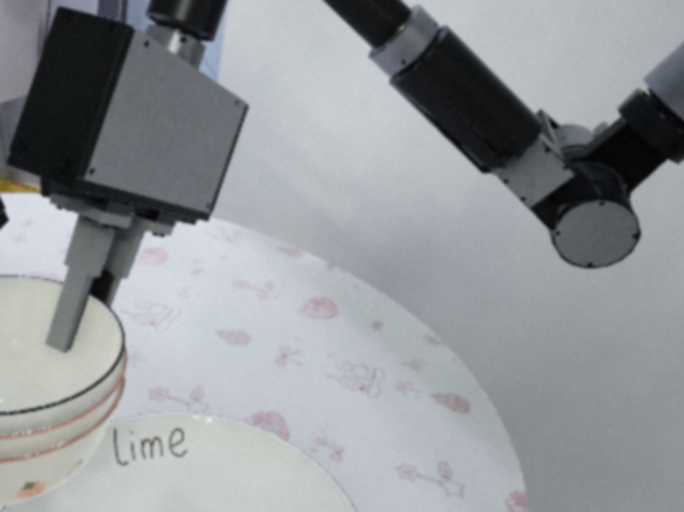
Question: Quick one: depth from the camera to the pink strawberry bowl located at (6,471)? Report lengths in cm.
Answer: Around 32.2 cm.

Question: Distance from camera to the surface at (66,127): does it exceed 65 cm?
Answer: No.

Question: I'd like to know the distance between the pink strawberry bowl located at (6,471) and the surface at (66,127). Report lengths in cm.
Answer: Around 16.1 cm.

